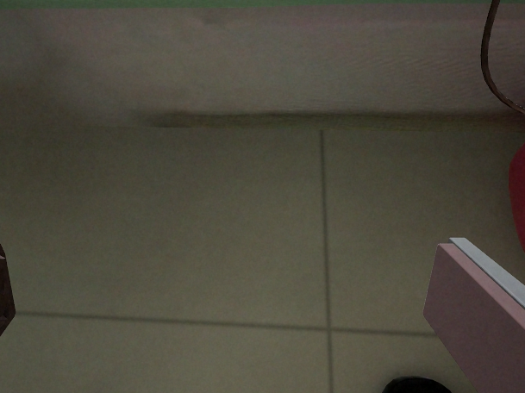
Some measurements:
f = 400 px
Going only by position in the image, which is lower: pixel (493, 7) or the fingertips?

The fingertips.

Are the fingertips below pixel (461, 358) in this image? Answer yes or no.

No.

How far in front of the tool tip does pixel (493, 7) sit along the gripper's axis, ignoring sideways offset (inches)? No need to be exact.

8

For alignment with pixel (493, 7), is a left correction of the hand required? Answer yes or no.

No.

